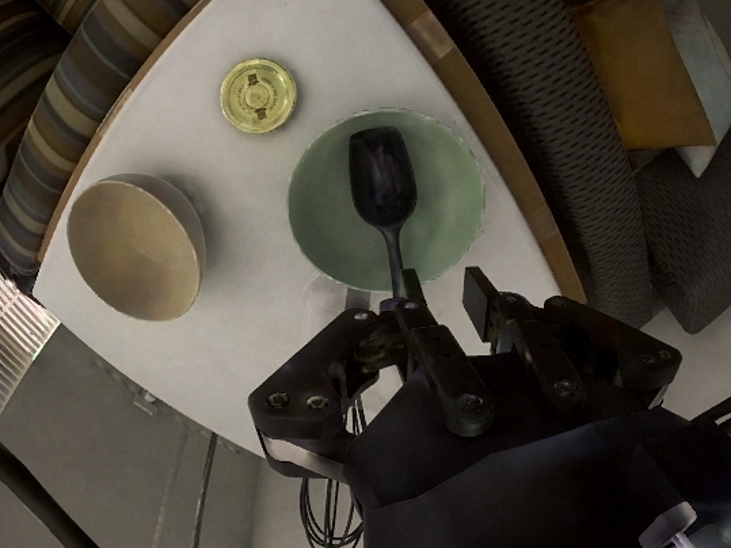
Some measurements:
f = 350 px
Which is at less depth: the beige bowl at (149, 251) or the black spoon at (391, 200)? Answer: The black spoon.
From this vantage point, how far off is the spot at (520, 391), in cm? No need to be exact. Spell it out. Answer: Eight centimetres.
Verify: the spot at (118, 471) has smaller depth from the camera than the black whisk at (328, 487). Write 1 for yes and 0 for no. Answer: 0
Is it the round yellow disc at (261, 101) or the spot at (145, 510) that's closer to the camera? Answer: The round yellow disc at (261, 101).
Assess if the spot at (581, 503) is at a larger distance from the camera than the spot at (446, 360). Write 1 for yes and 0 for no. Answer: 0
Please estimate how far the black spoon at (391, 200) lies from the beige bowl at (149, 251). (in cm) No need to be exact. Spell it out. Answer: Twenty-seven centimetres.
